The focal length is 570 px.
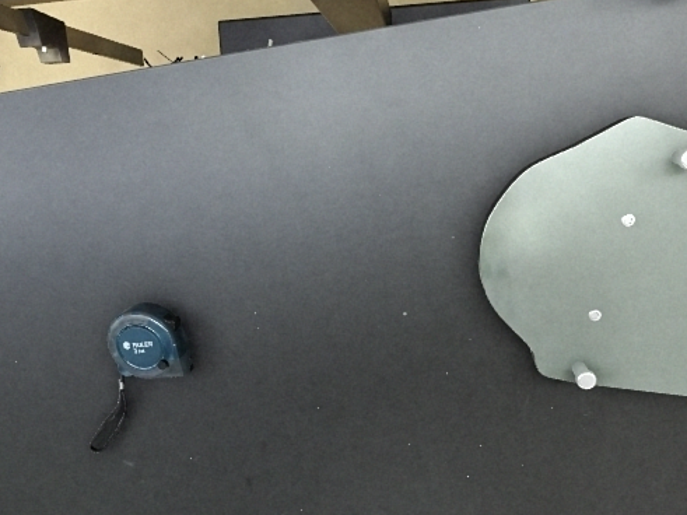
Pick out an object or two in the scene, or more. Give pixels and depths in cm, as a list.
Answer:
- dark blue tape measure (144,342): 44.9 cm

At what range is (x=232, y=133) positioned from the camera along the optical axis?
0.442m

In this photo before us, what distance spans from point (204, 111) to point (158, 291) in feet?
0.504

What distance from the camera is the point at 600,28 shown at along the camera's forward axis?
39.5 centimetres

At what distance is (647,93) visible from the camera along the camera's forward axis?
1.306 ft

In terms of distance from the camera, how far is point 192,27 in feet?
3.792

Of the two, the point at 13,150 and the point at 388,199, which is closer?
the point at 388,199

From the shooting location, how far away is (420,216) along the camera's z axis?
17.08 inches

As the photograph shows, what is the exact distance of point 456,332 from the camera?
0.447 meters

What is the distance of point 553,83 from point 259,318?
0.278 meters

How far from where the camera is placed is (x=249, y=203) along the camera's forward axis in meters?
0.451

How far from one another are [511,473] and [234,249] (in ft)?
0.962

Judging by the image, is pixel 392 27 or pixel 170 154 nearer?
pixel 392 27

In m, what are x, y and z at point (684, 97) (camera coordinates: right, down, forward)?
(0.224, -0.104, 0.396)

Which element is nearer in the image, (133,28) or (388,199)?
(388,199)

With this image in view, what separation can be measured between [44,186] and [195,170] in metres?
0.136

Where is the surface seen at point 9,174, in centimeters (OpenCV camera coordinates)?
(-28.3, -7.0, 47.5)

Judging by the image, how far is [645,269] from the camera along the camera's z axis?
1.313 ft
